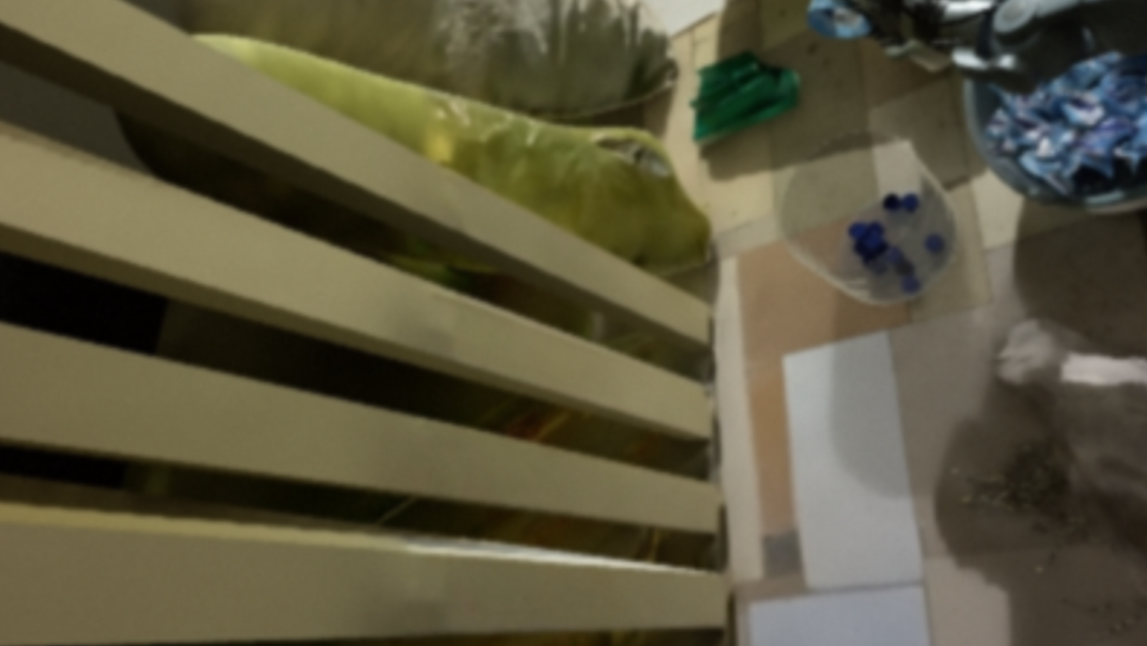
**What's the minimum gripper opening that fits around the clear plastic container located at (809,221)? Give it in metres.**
0.28

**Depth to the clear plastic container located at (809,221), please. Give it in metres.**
1.34

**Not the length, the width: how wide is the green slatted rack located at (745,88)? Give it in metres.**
0.20

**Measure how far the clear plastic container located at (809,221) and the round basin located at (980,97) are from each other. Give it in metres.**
0.32

